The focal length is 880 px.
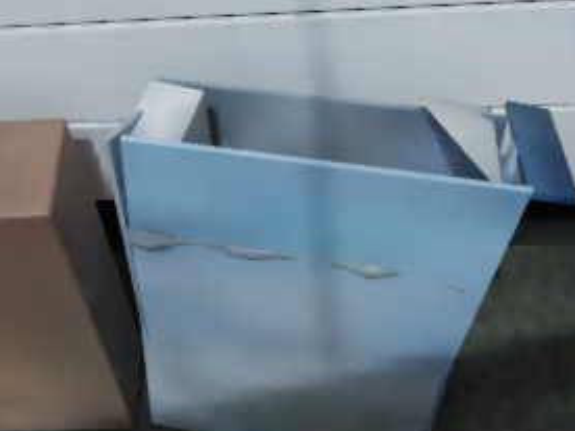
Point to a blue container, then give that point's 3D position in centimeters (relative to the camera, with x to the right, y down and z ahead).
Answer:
[348,207], at (2.6, -0.4, 38.3)

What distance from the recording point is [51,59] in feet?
1.55

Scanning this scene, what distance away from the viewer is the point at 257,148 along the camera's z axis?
465 millimetres

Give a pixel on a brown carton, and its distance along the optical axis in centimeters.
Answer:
(17, 332), 52.5 centimeters

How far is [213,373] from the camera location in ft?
1.79

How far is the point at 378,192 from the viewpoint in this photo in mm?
371

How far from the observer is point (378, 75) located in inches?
19.02

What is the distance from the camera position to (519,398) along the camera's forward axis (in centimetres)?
63.6

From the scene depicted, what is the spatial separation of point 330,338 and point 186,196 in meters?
0.13

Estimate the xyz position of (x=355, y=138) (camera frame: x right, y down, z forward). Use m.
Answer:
(0.033, -0.038, 0.444)

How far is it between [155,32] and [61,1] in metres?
0.05

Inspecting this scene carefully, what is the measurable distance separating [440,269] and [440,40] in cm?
12.9

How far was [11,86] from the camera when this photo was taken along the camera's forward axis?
0.49 m

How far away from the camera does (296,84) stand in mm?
488

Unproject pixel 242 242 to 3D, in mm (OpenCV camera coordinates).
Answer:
(-22, 13, 422)

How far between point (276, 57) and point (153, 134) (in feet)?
0.33
